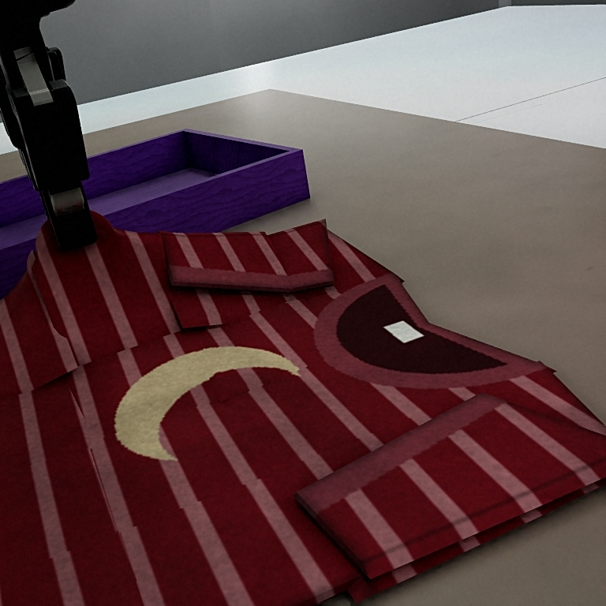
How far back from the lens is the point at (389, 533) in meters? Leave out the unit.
0.273

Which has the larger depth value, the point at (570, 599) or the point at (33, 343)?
point at (33, 343)

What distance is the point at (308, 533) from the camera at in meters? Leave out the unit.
0.285

